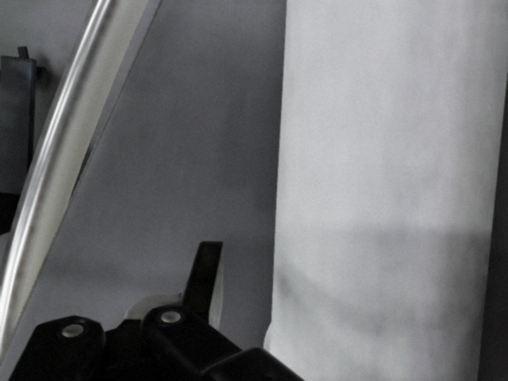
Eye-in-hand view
What distance along the pointing axis separates the jaws from the spot at [264, 260]? (in inches)
=> about 1.3 inches
To get the tool pointing straight at the spot at [264, 260], which way do I go and by how much? (in inches)
=> left by 1.2 inches and down by 0.7 inches
gripper axis vs the spot at [127, 5]: inside 2 inches? Write 1 for yes and 0 for no.
=> 0
Sideways adjustment for the spot at [241, 15]? (in inches)
=> left by 1.6 inches
Estimate how much forward motion is left before the fingertips draw even with the spot at [127, 5]. (in inches)
=> about 5.6 inches
